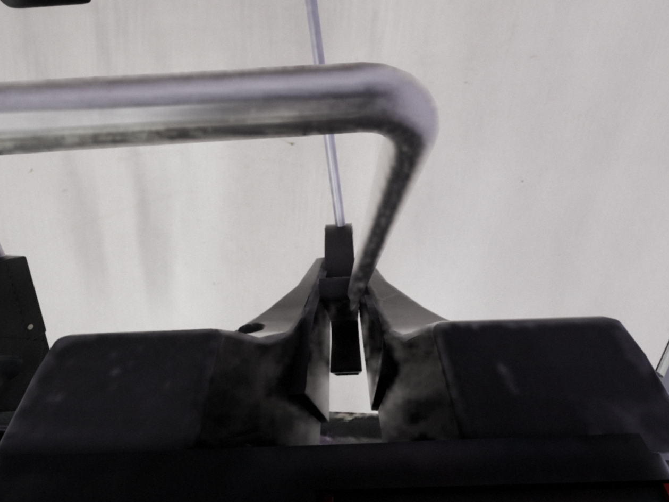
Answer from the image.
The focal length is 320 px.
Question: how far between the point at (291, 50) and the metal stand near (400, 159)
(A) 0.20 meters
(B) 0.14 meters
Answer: A

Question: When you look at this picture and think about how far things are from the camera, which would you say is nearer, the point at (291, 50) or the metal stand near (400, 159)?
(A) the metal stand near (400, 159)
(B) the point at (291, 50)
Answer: A

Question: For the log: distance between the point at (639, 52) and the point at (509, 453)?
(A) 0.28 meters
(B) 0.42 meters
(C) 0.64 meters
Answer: A

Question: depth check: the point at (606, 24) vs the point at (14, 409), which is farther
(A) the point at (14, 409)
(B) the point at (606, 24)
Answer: B

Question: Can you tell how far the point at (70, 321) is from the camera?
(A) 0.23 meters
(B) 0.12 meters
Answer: A

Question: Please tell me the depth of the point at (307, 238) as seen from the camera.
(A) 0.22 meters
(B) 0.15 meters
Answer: A

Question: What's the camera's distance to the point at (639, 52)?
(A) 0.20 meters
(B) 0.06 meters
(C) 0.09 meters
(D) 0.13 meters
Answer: A

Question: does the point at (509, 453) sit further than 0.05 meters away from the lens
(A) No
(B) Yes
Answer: A

